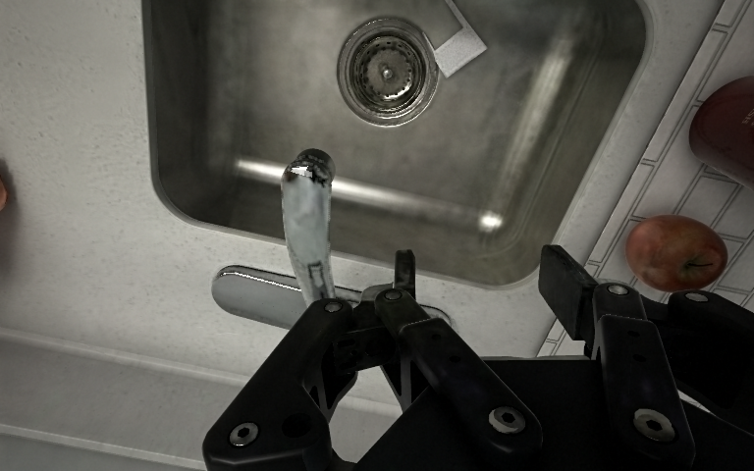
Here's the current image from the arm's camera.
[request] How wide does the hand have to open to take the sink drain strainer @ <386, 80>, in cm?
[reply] Approx. 8.1cm.
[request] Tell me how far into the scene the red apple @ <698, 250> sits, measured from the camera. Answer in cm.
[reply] Approx. 29.5cm.
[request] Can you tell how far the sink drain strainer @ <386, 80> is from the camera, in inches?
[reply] Approx. 18.8in.
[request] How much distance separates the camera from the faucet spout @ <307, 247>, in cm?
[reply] Approx. 21.7cm.
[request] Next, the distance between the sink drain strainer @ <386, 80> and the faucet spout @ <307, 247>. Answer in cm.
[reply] Approx. 33.1cm.
